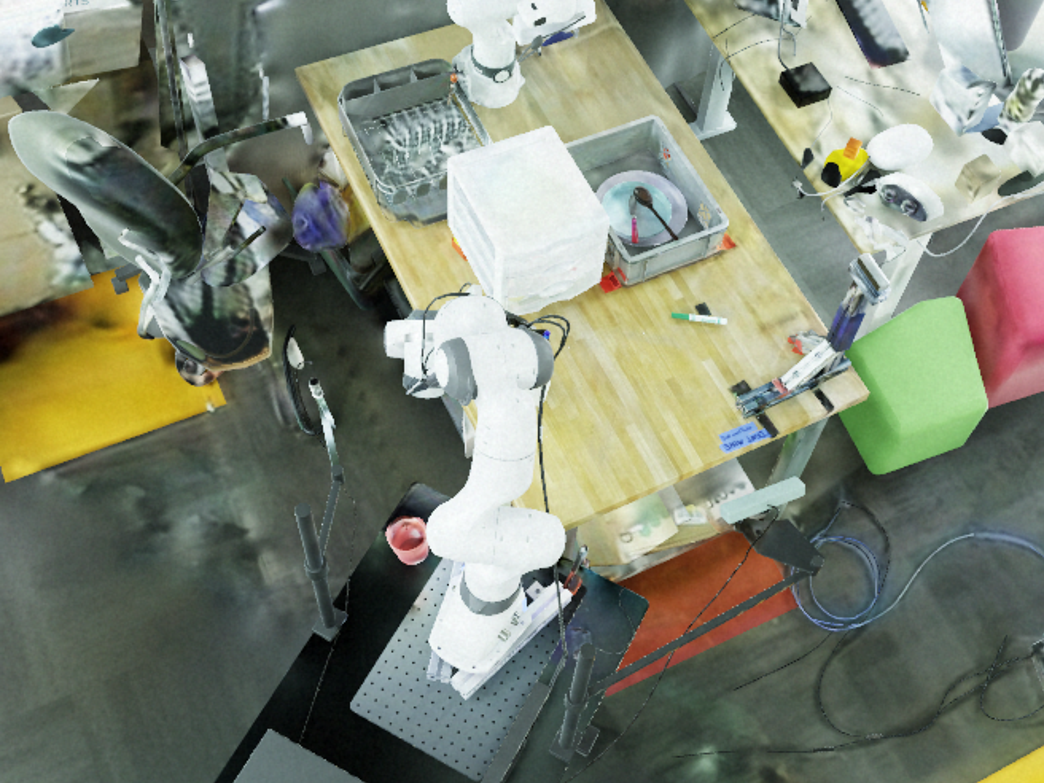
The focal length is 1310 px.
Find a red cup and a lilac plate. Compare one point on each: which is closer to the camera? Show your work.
Red cup: pixel (408, 546), depth ~ 283.0 cm
Lilac plate: pixel (678, 214), depth ~ 340.1 cm
Depths: 283.0 < 340.1
Closer: red cup
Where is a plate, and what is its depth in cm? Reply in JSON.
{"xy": [621, 226], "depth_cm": 335.7}
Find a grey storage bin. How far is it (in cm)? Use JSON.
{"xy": [602, 148], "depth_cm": 341.9}
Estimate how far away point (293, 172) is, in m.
3.98
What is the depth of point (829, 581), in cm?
370.3
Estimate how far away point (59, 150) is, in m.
3.11
